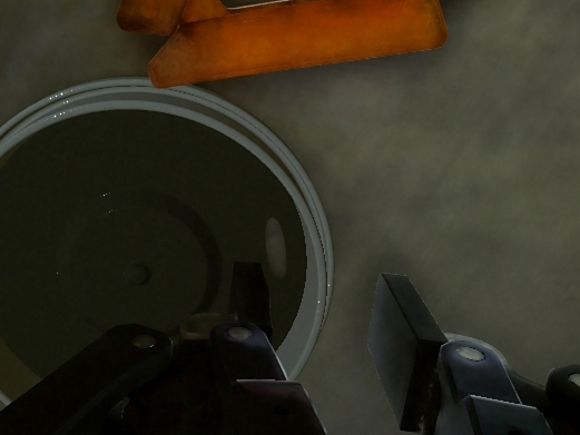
### How far does the point at (x=91, y=421) lie from the point of view of this shot?
~98 millimeters.

### Say how far the point at (x=262, y=53) is from the point at (x=252, y=310).
~60 millimeters.

### What's the z-distance of the point at (x=434, y=386) from the camera?
~132 millimeters.

### Which object lies further away from the lens, the point at (x=49, y=431) or the point at (x=234, y=29)?
The point at (x=234, y=29).

